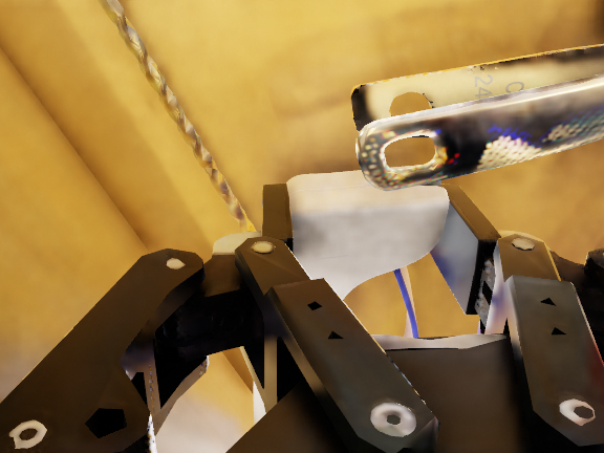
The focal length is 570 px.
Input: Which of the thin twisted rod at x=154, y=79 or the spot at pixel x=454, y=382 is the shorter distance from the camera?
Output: the spot at pixel x=454, y=382
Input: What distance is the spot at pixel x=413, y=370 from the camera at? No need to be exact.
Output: 9 centimetres
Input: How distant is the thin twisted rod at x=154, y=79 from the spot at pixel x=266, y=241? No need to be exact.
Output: 7 centimetres
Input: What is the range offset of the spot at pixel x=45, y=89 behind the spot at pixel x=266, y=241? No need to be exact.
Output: 4 centimetres
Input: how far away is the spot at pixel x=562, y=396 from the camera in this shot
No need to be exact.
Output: 8 centimetres
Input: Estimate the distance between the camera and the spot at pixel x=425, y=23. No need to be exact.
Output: 16 centimetres
